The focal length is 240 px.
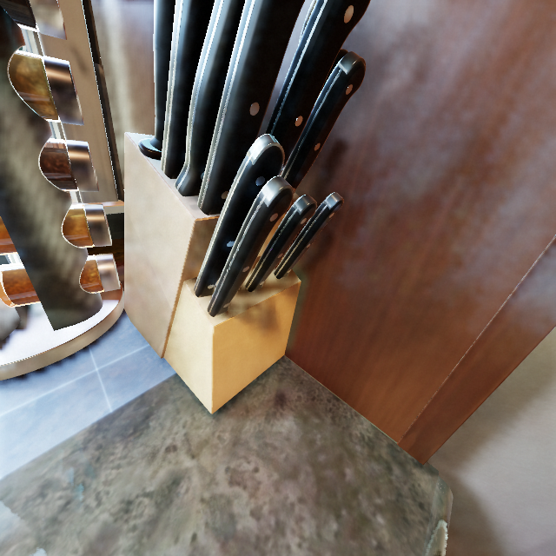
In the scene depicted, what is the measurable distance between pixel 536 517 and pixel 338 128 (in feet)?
1.150

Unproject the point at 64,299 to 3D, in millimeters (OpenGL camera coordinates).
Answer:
(-214, -21, -238)

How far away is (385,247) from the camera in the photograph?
179 mm

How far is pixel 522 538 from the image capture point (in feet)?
0.677

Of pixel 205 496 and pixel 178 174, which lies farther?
pixel 205 496

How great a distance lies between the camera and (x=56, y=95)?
178 mm

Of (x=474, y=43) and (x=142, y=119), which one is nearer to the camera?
(x=474, y=43)

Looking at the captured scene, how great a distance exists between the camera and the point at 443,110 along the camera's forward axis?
0.136m

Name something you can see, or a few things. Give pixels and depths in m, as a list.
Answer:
- spice jar (46,73): 0.172 m
- steak knife (272,251): 0.162 m
- kitchen knife (331,29): 0.100 m

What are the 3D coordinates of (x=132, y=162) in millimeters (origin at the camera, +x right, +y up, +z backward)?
(-99, 79, -161)

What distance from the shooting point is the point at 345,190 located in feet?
0.610

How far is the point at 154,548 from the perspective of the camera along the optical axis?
0.147 meters

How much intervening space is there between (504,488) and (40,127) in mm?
484

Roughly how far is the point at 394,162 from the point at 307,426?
0.234 metres

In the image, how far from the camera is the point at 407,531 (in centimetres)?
17.1

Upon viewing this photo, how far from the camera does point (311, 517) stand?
170 millimetres

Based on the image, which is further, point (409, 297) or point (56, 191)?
point (56, 191)

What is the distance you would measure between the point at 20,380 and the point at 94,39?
489 millimetres
